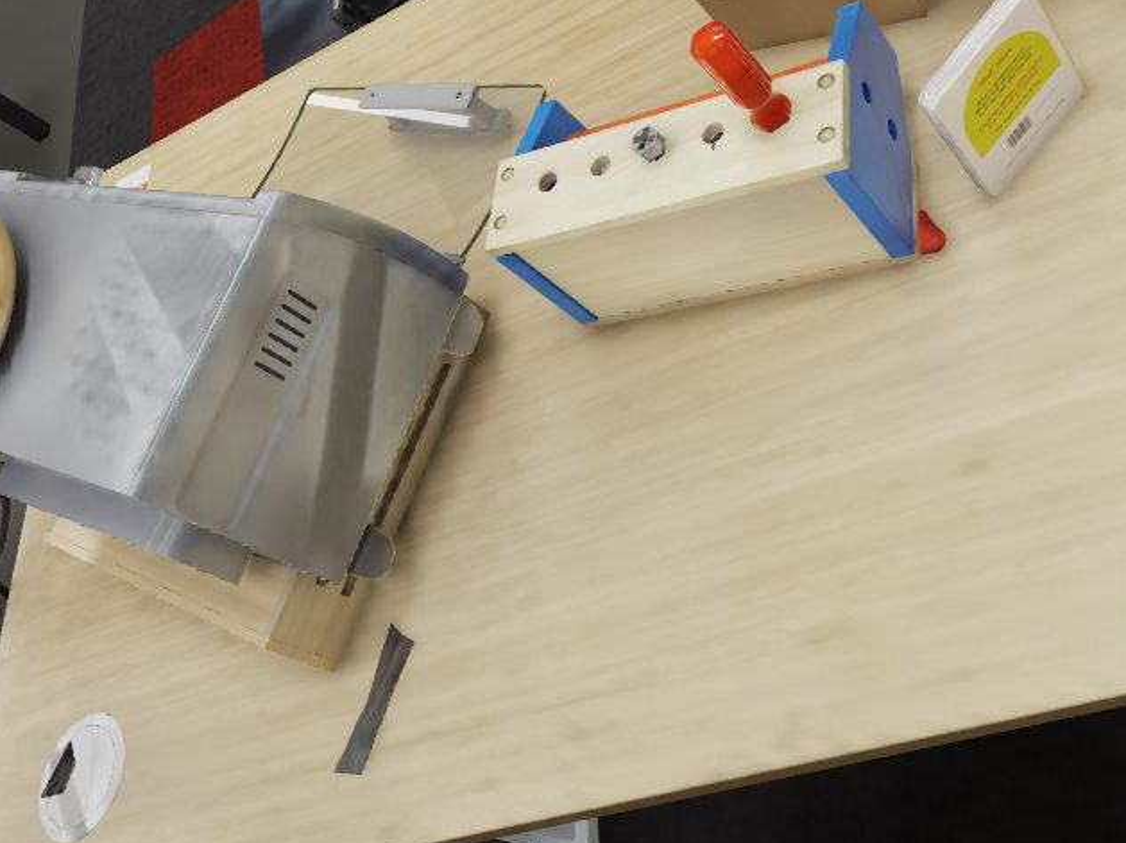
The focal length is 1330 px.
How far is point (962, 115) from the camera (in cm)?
74.9
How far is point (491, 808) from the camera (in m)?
0.797
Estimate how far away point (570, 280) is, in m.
0.878
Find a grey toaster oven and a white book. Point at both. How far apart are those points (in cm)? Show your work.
Grey toaster oven: pixel (190, 364), depth ≈ 75.5 cm
White book: pixel (965, 97), depth ≈ 74.4 cm
Offset across the image ≈ 46.4 cm
Depth offset = 75.5 - 74.4 = 1.1 cm
Straight-line distance = sqrt(offset across the image^2 + depth offset^2) = sqrt(46.4^2 + 1.1^2) = 46.4 cm
